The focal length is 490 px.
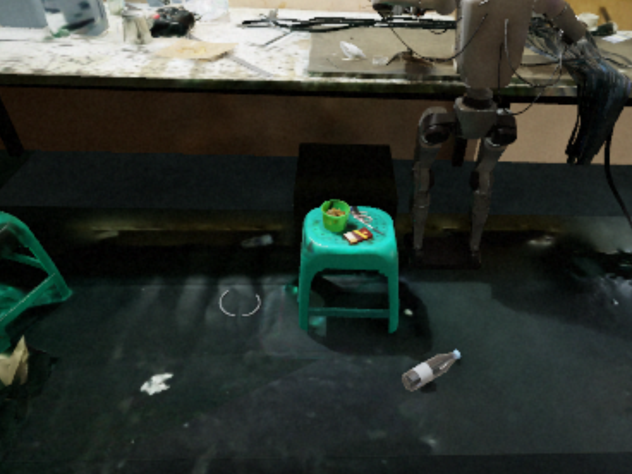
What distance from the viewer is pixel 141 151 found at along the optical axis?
2768 mm

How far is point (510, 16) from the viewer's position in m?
1.34

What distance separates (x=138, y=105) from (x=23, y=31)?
679 millimetres

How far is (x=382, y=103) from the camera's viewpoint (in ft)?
8.24

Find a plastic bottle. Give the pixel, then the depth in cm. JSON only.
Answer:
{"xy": [430, 373], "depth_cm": 157.1}

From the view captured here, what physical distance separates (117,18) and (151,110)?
1.858 ft

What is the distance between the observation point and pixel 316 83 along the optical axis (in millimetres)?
1626

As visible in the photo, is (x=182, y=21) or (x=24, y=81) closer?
(x=24, y=81)

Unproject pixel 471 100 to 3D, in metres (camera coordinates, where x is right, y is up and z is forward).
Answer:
(0.498, 0.437, 1.511)

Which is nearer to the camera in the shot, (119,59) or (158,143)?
(119,59)

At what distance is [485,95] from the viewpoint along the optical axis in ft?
4.91

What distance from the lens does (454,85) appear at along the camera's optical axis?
1612 mm

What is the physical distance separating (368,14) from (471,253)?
3.881 ft

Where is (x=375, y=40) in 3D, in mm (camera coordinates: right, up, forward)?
(235, 766, 1881)

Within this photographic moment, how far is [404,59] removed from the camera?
169.5cm

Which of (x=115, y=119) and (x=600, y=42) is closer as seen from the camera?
(x=600, y=42)

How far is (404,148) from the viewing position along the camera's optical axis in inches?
105.23

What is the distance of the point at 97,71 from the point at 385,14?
0.96 m
